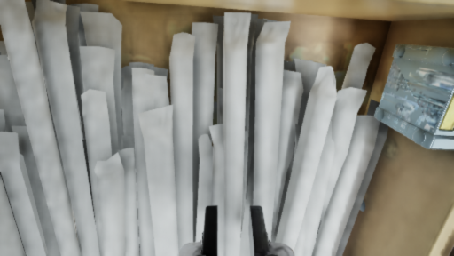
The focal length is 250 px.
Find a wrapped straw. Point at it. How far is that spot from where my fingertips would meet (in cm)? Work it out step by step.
Where the fingertips would meet: at (233, 217), depth ≈ 15.4 cm
Wrapped straw: at (234, 129), depth ≈ 13.4 cm
Ahead = object depth − fingertip depth = 13.4 − 15.4 = -2.0 cm
Right of the fingertips ≈ 0.0 cm
Down from the fingertips ≈ -5.5 cm
Distance = √(ahead² + right² + down²) = √((-2.0)² + 0.0² + (-5.5)²) = 5.9 cm
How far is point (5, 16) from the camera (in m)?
0.104
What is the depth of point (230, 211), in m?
0.156
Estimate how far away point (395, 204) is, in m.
0.141
